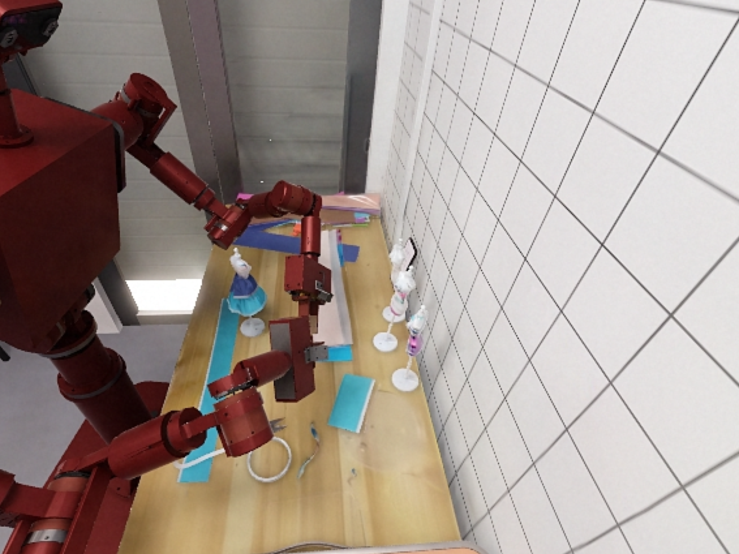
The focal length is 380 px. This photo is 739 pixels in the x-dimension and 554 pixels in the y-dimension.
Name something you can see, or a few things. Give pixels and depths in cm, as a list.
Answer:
- white dress form (252, 300): 88.4 cm

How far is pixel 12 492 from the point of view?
17.63 inches

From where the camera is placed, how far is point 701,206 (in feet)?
1.030

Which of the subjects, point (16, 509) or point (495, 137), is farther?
point (495, 137)

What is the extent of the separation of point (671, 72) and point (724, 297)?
19.0 cm

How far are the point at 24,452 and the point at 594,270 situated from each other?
1976 millimetres

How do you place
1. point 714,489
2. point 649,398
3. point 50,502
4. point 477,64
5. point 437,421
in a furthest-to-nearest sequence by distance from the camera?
1. point 437,421
2. point 477,64
3. point 50,502
4. point 649,398
5. point 714,489

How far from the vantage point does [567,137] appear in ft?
1.518

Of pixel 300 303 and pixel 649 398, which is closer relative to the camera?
pixel 649 398

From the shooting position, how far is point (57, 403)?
154.0cm

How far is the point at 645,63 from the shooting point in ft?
1.178

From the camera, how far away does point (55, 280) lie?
0.605m

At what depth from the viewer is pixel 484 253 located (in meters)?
0.676

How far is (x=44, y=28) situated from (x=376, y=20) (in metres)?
0.969

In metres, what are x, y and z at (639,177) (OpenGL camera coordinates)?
(0.247, 0.092, -0.369)

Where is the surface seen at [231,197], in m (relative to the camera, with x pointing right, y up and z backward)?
(-0.564, 0.321, -1.494)

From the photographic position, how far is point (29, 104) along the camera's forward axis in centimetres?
58.3

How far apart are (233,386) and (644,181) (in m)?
0.500
